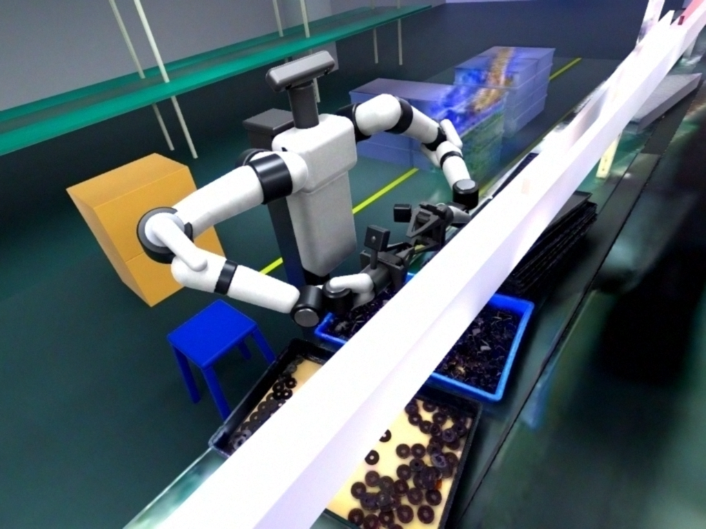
Q: Looking at this photo, what's the depth of the black ring tray near (223, 433)? Give it in centimetres. Round it. Tell me briefly.
A: Maybe 86 cm.
Q: Determine whether pixel (190, 456) is located at a distance greater than 240 cm from the camera. Reply YES or NO.
A: NO
Q: what is distance of pixel (287, 322) to the camera
Give it in centimetres. Round it. Tell me briefly.
A: Pixel (287, 322) sits about 217 cm away.
Q: Let me know how far beyond pixel (650, 175) pixel (169, 285) sits along the viewing direction. Give it in centimetres. Round it. Tell me briefly.
A: Pixel (169, 285) is 92 cm farther back.
